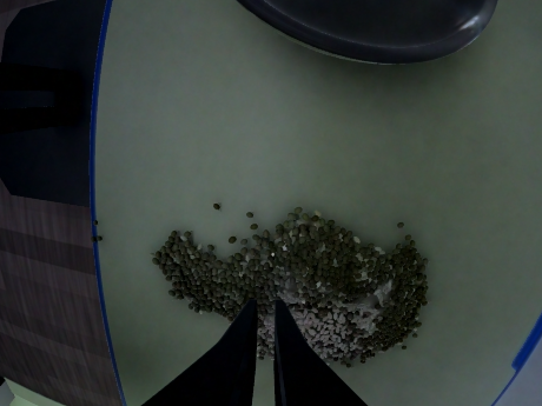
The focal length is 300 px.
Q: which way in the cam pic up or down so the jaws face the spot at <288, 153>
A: Up.
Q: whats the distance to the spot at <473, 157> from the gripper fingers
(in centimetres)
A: 17.1 cm.
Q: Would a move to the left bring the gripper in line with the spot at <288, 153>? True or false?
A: False.
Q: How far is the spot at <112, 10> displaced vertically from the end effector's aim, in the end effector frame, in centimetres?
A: 13.3 cm up.
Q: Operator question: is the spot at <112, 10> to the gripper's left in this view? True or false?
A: True.
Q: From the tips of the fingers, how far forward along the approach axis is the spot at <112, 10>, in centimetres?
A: 10.5 cm.
